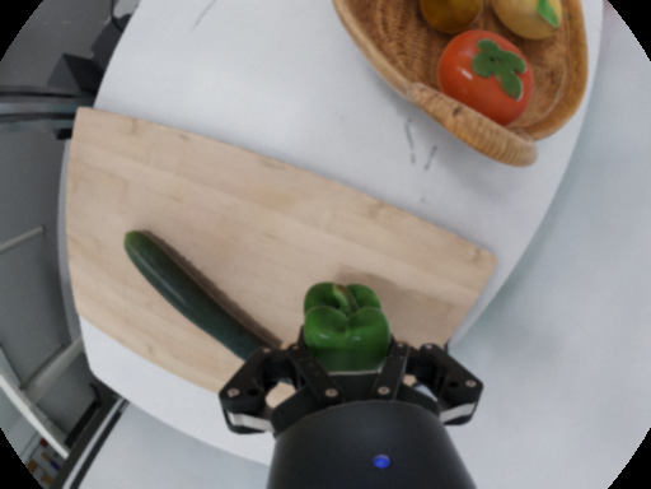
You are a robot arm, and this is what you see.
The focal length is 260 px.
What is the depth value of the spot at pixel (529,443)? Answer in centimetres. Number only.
19.8
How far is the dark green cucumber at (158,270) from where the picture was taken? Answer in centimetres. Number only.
22.1
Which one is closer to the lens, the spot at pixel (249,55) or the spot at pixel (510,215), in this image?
spot at pixel (249,55)
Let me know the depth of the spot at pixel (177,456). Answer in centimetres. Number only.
58.5
